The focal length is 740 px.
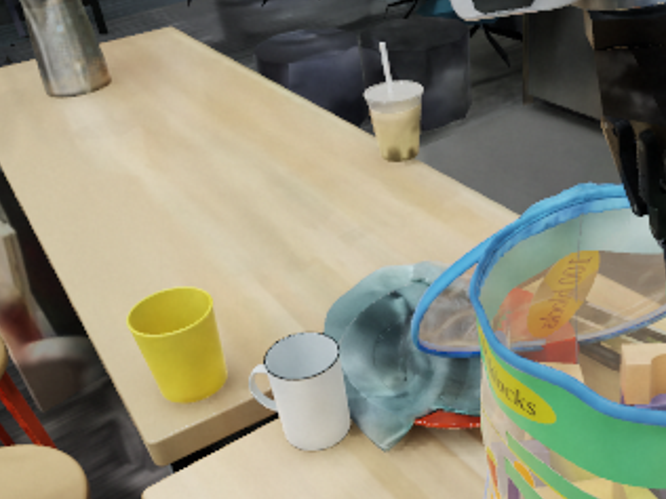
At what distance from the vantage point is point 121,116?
168.8 cm

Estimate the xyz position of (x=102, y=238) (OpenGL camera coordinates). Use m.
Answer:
(-0.354, 0.012, -1.197)

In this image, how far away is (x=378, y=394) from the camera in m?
0.739

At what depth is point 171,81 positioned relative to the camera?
186.6cm

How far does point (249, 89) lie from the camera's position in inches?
68.38

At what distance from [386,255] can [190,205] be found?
0.389 metres

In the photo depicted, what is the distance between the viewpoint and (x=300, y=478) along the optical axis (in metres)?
0.696

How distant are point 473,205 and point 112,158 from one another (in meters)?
0.730

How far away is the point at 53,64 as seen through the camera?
1.822 meters

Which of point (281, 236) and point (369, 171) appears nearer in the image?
point (281, 236)

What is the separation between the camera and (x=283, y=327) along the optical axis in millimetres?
919

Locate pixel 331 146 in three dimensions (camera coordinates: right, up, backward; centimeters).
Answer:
(0.2, 18.5, -139.3)

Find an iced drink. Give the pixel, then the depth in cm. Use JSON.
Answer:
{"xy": [397, 97], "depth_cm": 124.0}

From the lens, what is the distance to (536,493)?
1.266ft

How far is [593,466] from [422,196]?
0.857 m

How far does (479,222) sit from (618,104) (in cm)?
76.4

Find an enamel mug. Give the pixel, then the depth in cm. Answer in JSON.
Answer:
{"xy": [321, 403], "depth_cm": 69.4}

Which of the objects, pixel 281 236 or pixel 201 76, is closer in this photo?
pixel 281 236

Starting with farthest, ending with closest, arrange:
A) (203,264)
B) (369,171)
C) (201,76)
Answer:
(201,76) > (369,171) > (203,264)
